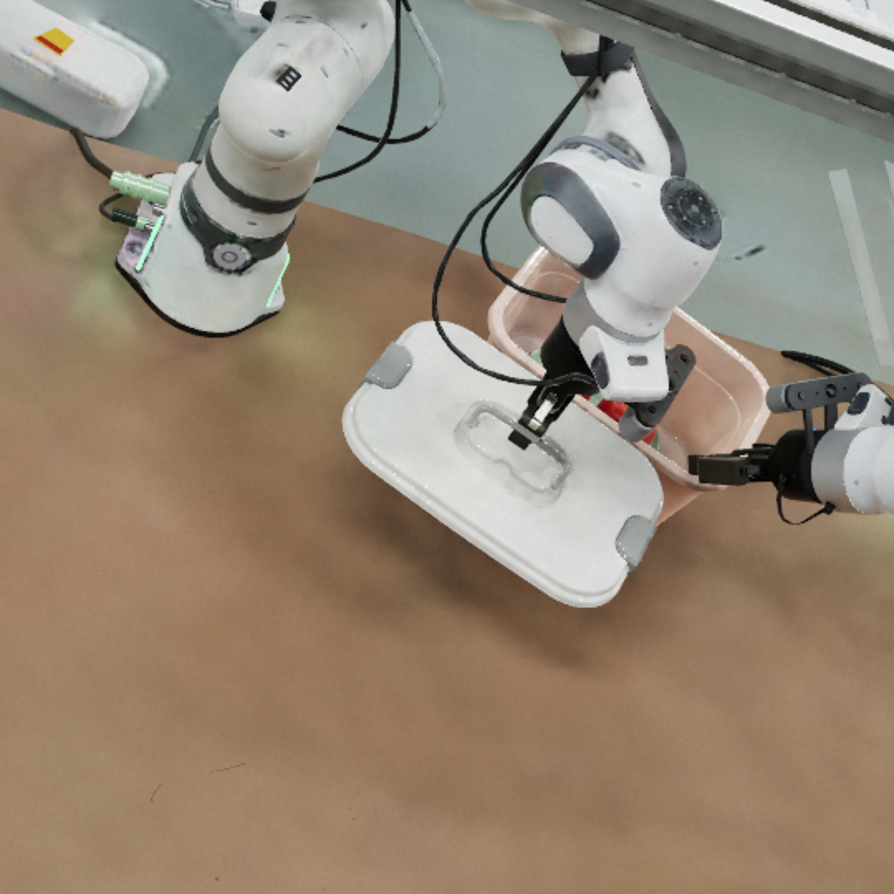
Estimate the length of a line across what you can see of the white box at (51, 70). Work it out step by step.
True size ≈ 15.8 cm
Endpoints: (33, 105), (76, 25)
Apparent size = √((76 - 33)² + (105 - 25)²) = 91 px
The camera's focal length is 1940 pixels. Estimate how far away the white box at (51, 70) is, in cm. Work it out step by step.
Depth = focal length · true size / apparent size = 1940 · 15.8 / 91 = 336.8 cm
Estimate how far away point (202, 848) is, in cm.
174.3
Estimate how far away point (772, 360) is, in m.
2.54
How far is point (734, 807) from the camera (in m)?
2.06
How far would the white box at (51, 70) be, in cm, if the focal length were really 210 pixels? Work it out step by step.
Depth = focal length · true size / apparent size = 210 · 15.8 / 91 = 36.5 cm
